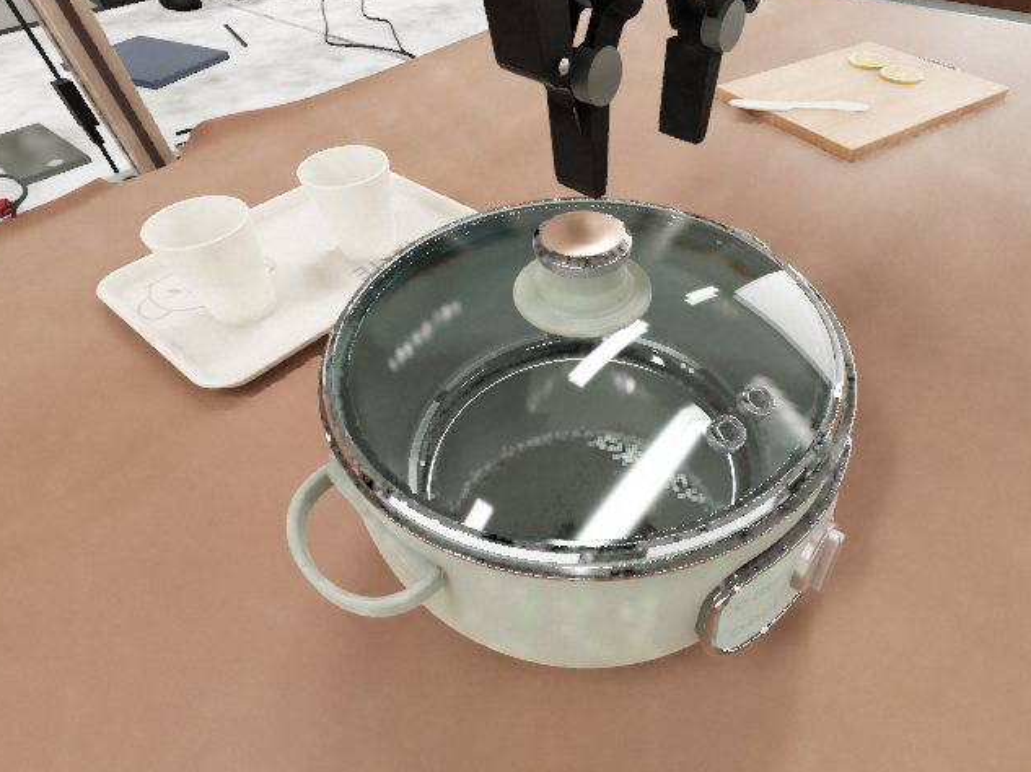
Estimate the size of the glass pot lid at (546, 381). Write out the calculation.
Actual size ~ 22.4 cm
Opposite edges: (322, 381), (845, 381)
Size in the image = 845 - 322 = 523 px
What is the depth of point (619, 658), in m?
0.24
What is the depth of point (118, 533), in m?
0.36
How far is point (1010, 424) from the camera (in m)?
0.41
